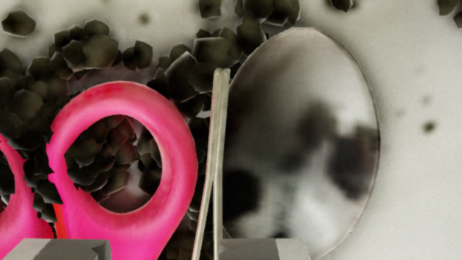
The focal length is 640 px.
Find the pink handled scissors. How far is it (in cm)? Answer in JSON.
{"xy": [131, 231], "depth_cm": 13.0}
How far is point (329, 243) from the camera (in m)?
0.132
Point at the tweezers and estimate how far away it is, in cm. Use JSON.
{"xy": [214, 164], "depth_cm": 12.1}
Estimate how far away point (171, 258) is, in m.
0.137
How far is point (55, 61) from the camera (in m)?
0.124
